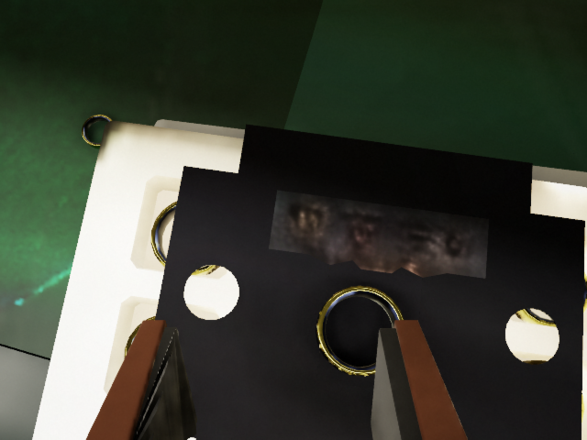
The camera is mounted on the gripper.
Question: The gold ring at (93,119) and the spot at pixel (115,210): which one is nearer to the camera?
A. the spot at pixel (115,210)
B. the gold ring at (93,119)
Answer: A

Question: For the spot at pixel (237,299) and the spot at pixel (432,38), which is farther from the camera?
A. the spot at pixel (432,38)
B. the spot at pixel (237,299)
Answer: A

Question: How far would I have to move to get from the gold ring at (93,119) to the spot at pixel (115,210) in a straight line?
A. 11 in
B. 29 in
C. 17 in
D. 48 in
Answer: A

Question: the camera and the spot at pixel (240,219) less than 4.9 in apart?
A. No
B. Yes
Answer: A

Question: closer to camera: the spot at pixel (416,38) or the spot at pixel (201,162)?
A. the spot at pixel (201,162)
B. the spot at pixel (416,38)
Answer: A

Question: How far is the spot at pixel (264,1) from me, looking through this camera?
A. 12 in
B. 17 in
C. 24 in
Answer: B

